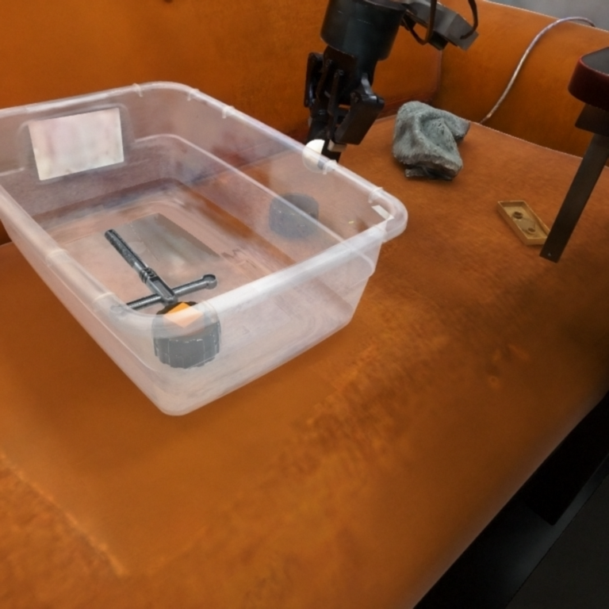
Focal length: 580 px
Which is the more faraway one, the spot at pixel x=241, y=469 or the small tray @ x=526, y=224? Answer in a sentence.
Of the spot at pixel x=241, y=469 and the small tray @ x=526, y=224, the one sitting further away is the small tray @ x=526, y=224.
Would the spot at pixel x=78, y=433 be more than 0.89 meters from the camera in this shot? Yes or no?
no
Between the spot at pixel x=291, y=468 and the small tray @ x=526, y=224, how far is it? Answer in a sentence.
The vector from the small tray @ x=526, y=224 to the spot at pixel x=291, y=468 has a length of 0.485 meters.
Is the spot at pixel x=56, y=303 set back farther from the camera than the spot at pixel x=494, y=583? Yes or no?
no
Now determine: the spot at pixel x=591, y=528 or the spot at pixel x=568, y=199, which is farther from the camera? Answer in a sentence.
Comparing the spot at pixel x=568, y=199 and the spot at pixel x=591, y=528, the more distant object is the spot at pixel x=591, y=528.
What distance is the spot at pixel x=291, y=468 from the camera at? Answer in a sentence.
The spot at pixel x=291, y=468 appears at a camera distance of 0.458 meters.
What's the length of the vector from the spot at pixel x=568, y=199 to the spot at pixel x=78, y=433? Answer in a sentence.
The distance separating the spot at pixel x=568, y=199 and the spot at pixel x=78, y=433 is roughly 0.456 meters.
